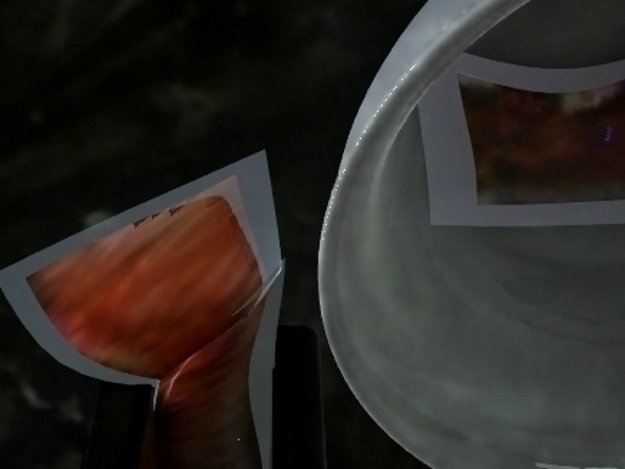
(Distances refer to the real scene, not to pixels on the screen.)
point-to-point distance pixel 485,290–pixel 619,106: 4.9 cm.
pixel 496,234 distance to camera: 20.9 cm.
camera range to pixel 485,290: 21.0 cm.
